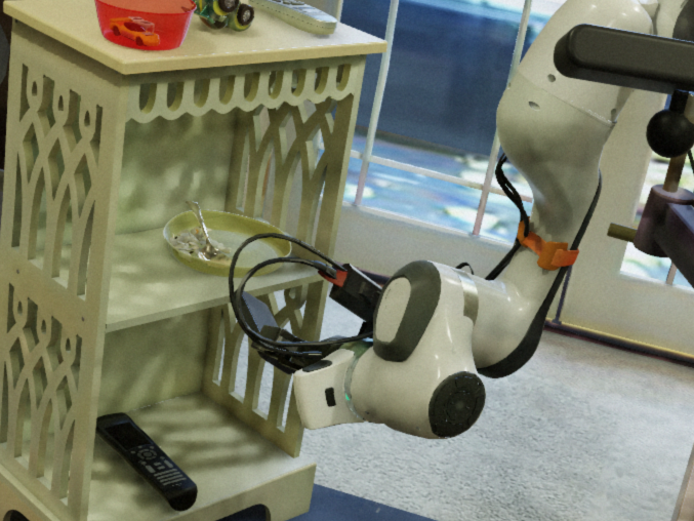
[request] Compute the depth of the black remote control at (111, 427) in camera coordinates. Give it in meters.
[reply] 1.93 m
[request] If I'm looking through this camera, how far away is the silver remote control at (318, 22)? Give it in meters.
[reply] 1.67 m
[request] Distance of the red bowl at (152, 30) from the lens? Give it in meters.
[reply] 1.47 m
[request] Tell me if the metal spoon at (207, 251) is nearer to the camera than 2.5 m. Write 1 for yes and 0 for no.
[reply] 1
